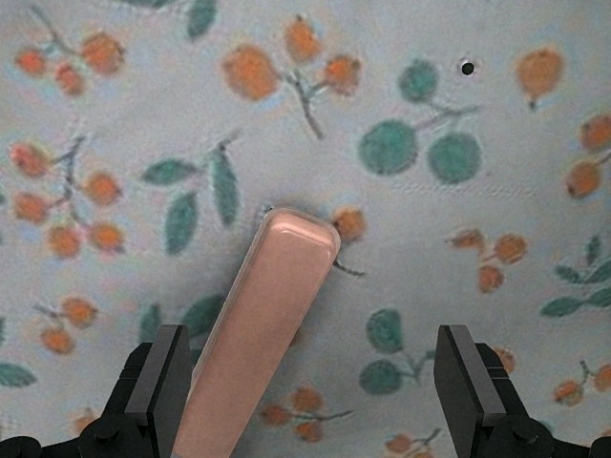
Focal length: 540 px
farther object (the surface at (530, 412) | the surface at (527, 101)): surface at (530, 412)
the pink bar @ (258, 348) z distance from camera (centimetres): 33.5
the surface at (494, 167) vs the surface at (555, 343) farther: surface at (555, 343)
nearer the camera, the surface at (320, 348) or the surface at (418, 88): surface at (418, 88)
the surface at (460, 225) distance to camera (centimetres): 33.0
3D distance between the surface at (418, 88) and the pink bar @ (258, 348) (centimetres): 18.0
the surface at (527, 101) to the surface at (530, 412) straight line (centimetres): 22.7
